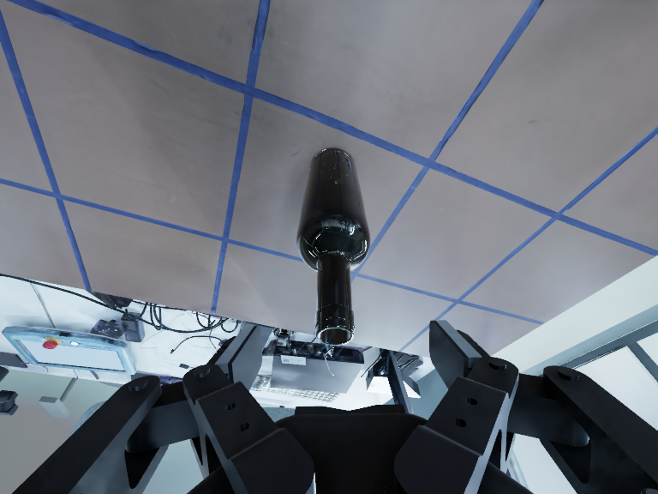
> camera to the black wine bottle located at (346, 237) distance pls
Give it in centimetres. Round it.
24
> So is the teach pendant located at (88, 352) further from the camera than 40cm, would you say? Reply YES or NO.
YES
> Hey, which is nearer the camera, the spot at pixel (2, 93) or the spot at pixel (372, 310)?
spot at pixel (2, 93)
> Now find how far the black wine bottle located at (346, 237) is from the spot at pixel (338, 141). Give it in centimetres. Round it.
17
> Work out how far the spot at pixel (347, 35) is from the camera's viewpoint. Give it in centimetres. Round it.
28
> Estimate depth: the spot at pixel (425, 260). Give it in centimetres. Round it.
50
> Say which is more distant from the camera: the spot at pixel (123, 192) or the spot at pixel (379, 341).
spot at pixel (379, 341)
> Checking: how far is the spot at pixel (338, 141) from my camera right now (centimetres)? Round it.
35
